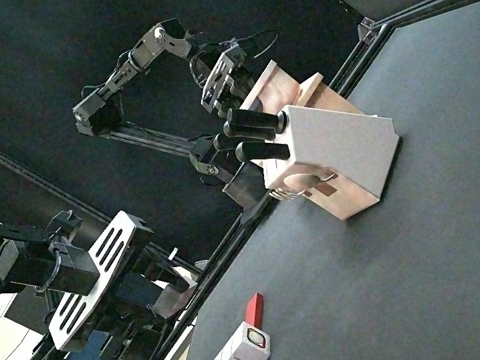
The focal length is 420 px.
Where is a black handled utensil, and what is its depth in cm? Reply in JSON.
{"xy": [267, 150], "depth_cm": 38.2}
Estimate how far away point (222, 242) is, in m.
1.10
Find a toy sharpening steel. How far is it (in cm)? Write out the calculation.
Pixel: (266, 119)
Edges: (227, 120), (286, 122)
Apparent size = sqrt((286 - 227)^2 + (122 - 120)^2) = 59 px
Physical size ≈ 5.7 cm
Depth = focal length * physical size / apparent size = 420 * 5.7 / 59 = 40.6 cm
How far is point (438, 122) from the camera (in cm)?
41.9
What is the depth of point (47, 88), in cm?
98.8
